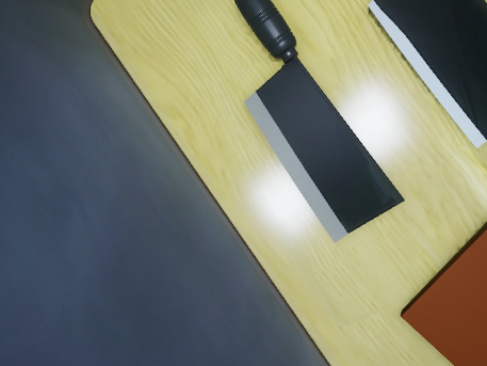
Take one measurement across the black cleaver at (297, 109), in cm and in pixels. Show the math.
Real size ≈ 7.5 cm
Edges: (263, 133), (323, 92)
Apparent size = √((323 − 263)² + (133 − 92)²) = 73 px
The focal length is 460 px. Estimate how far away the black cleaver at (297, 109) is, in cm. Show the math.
Distance = focal length × real size / apparent size = 460 × 7.5 / 73 = 47.3 cm
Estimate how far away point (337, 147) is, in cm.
47.9
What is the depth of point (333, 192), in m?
0.481
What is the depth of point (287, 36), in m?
0.465
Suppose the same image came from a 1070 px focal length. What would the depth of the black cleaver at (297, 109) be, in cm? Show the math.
Distance = focal length × real size / apparent size = 1070 × 7.5 / 73 = 109.9 cm
